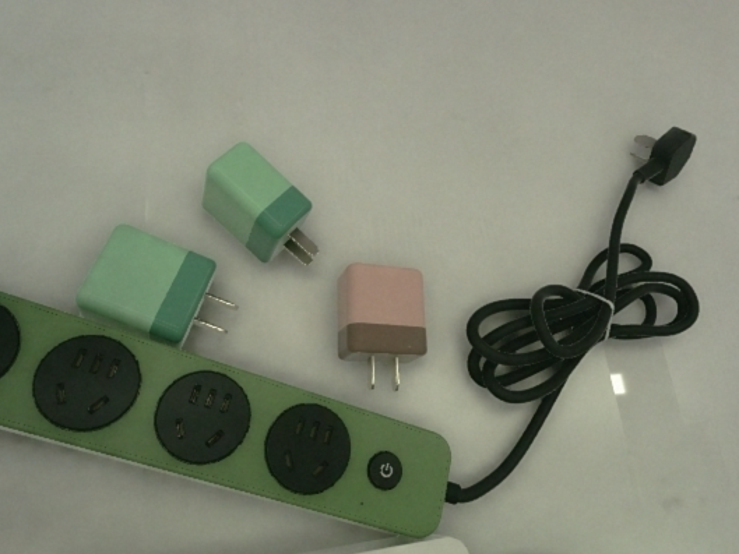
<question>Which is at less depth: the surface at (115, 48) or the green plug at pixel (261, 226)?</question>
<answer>the green plug at pixel (261, 226)</answer>
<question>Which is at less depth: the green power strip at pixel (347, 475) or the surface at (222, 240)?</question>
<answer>the green power strip at pixel (347, 475)</answer>
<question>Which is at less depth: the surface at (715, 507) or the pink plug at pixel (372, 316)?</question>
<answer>the pink plug at pixel (372, 316)</answer>
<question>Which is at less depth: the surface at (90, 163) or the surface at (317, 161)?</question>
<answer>the surface at (90, 163)</answer>
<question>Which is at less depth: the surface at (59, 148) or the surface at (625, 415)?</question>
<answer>the surface at (59, 148)</answer>
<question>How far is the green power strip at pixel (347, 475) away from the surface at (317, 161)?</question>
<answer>about 173 mm</answer>
